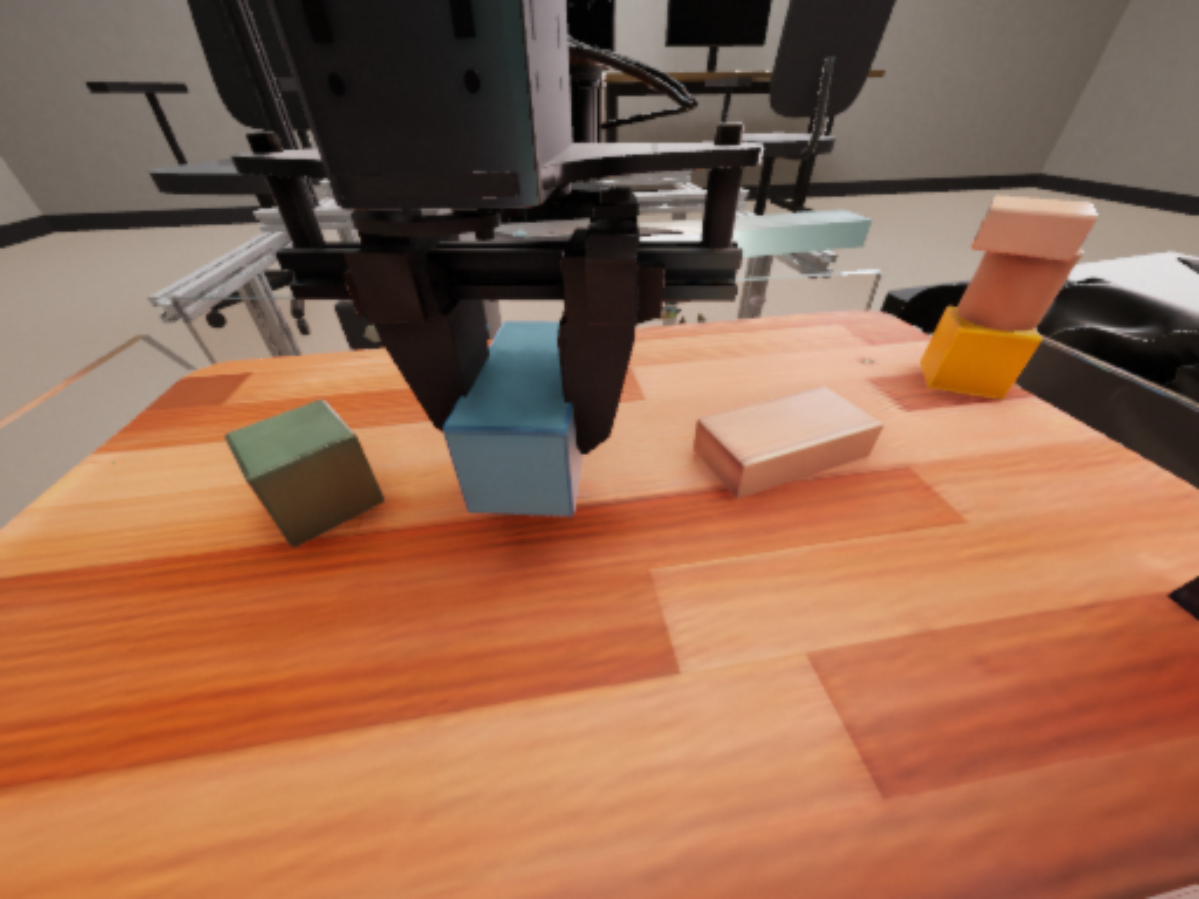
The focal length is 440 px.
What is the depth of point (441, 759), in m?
0.093
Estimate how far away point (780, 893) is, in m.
0.077
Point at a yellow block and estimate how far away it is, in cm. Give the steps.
Location: (958, 354)
Opposite edges: (969, 393), (987, 328)
Size in pixels = √((987 − 969)² + (393 − 328)²) = 67 px
Actual size ≈ 2.9 cm
Distance = focal length × actual size / size in pixels = 440 × 2.9 / 67 = 19.0 cm
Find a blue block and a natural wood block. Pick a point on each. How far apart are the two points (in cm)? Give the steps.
Blue block: pixel (521, 422), depth ≈ 10.1 cm
Natural wood block: pixel (802, 434), depth ≈ 15.4 cm
Offset across the image ≈ 8.8 cm
Depth offset = 15.4 − 10.1 = 5.3 cm
Distance = √(offset across the image² + depth offset²) = √(8.8² + 5.3²) = 10.3 cm
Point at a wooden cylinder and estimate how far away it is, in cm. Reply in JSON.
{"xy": [1019, 282], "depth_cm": 17.3}
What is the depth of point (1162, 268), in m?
0.486
